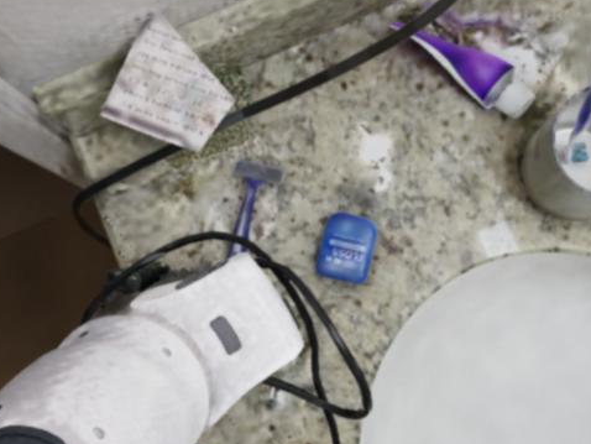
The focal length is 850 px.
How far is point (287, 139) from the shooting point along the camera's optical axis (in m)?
0.704

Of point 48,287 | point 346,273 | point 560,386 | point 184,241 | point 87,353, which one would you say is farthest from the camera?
point 48,287

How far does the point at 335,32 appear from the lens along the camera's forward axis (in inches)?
28.05

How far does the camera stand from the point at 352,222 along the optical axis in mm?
673

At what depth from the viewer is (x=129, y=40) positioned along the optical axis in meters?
0.631

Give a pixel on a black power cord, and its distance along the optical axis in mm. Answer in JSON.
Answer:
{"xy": [173, 87], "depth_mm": 610}

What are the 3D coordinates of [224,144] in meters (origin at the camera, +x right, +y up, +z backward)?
(-0.059, 0.064, -0.707)

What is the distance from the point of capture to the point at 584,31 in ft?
2.286

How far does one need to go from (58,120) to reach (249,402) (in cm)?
26.6

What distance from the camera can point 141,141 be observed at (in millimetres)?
713

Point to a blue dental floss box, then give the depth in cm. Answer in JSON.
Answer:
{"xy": [354, 256], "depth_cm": 66.8}

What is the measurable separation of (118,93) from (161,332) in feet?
0.796

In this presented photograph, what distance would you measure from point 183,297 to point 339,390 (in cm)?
25.9

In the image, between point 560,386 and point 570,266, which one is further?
point 560,386

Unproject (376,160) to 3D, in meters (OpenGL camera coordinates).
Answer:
(0.066, 0.051, -0.696)

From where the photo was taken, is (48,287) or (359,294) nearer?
(359,294)

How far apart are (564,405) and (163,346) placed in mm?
505

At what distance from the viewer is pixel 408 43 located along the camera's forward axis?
2.318ft

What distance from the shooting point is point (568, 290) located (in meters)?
0.768

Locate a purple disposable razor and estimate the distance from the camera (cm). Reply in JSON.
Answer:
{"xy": [259, 176], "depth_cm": 69.0}
